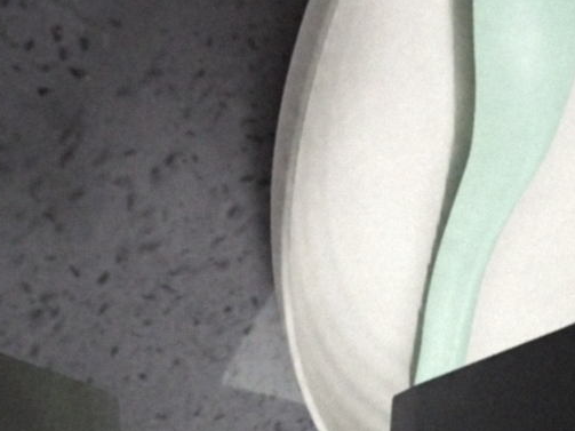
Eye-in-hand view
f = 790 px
(1) In this image, is the point at (215, 405) over 0.1 m away from the camera? Answer yes or no.
Solution: yes
(2) In this image, is the point at (489, 124) over 0.4 m away from the camera? Answer yes or no.
Solution: no
(3) In this image, is the point at (446, 165) over 0.1 m away from the camera? Answer yes or no.
Solution: yes
(4) In this image, is the point at (175, 89) over 0.07 m away from the camera? Answer yes or no.
Solution: yes
(5) In this image, is the point at (1, 281) over 0.071 m away from the camera? Answer yes or no.
Solution: yes
